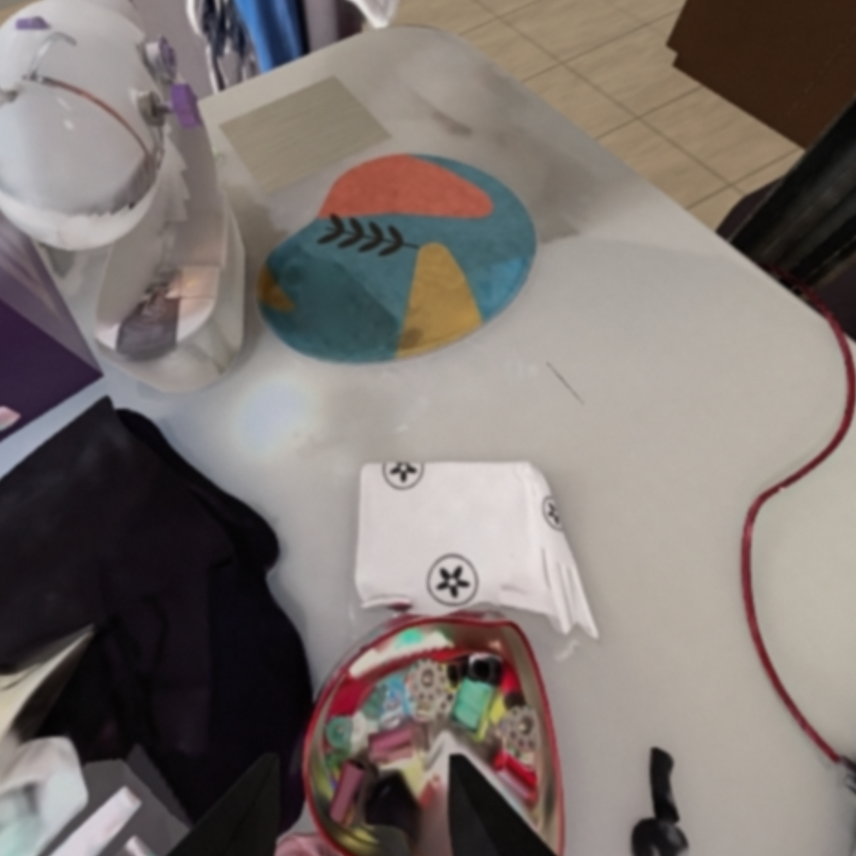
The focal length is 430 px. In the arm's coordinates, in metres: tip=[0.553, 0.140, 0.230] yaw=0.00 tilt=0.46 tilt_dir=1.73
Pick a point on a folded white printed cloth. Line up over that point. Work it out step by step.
Folded white printed cloth: at (433, 556)
Where the gripper would land: (391, 666)
Error right in the image ≈ 0.027 m
Error up in the image ≈ 0.060 m
Image right, in the arm's axes = (cos(yaw), sin(yaw)) = (cos(0.00), sin(0.00)) = (1.000, 0.000)
Image up, in the arm's axes = (-sin(yaw), cos(yaw)) = (0.000, 1.000)
Move = error right * image right + error up * image up = 0.027 * (1.000, 0.000) + 0.060 * (0.000, 1.000) = (0.027, 0.060) m
New position = tip + move = (0.553, 0.140) + (0.027, 0.060) = (0.580, 0.200) m
Distance to move = sqrt(0.027^2 + 0.060^2) = 0.066 m
Already lined up (within 0.02 m)? 0.066 >= 0.02, so no
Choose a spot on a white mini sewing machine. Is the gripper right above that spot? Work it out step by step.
White mini sewing machine: at (109, 100)
Where the gripper would land: (391, 666)
Error right in the image ≈ -0.123 m
Error up in the image ≈ 0.255 m
Image right, in the arm's axes = (cos(yaw), sin(yaw)) = (cos(0.00), sin(0.00)) = (1.000, 0.000)
Image up, in the arm's axes = (-sin(yaw), cos(yaw)) = (0.000, 1.000)
Move = error right * image right + error up * image up = -0.123 * (1.000, 0.000) + 0.255 * (0.000, 1.000) = (-0.123, 0.255) m
New position = tip + move = (0.553, 0.140) + (-0.123, 0.255) = (0.430, 0.395) m
Distance to move = sqrt((-0.123)^2 + 0.255^2) = 0.283 m
Lined up (within 0.02 m)? 0.283 >= 0.02, so no
